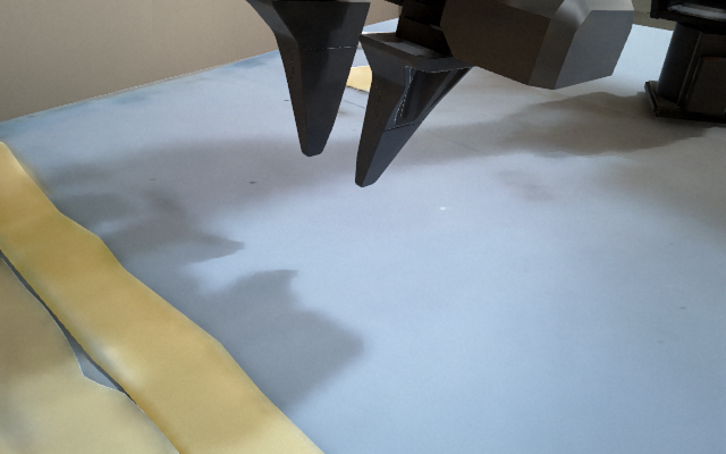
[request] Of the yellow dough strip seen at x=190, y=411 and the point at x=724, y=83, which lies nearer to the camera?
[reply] the yellow dough strip seen at x=190, y=411
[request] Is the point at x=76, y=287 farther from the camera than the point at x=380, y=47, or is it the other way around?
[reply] the point at x=76, y=287
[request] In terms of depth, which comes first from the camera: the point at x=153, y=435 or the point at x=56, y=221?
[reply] the point at x=153, y=435
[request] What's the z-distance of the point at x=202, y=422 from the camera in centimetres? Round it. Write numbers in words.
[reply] nineteen centimetres
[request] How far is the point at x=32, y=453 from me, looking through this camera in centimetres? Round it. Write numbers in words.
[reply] eighteen centimetres
